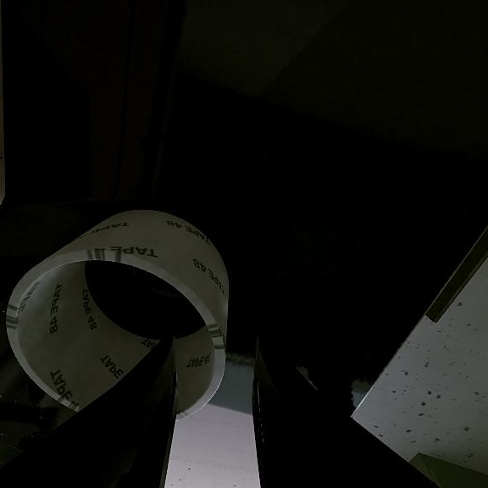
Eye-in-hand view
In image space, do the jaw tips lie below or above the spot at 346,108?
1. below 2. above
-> 1
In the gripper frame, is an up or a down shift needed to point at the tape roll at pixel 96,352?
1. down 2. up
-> 1
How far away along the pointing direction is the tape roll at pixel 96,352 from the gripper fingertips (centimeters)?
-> 2.3 cm.
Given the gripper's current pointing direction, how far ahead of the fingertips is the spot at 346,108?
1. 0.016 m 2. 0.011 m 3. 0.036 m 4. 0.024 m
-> 3
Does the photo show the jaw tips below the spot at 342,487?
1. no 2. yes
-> 1
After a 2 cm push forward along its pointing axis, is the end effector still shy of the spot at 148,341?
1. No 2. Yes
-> 2
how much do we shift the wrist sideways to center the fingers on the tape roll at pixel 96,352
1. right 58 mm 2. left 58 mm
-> 2
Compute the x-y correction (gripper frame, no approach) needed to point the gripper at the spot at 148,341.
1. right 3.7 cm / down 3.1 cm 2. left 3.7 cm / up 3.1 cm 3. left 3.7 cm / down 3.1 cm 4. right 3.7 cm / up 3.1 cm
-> 3
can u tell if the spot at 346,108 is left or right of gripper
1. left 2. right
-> 2
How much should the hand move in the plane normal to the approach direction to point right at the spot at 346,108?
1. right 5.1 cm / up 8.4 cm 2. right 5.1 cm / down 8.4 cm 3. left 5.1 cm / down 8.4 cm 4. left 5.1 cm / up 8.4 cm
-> 1
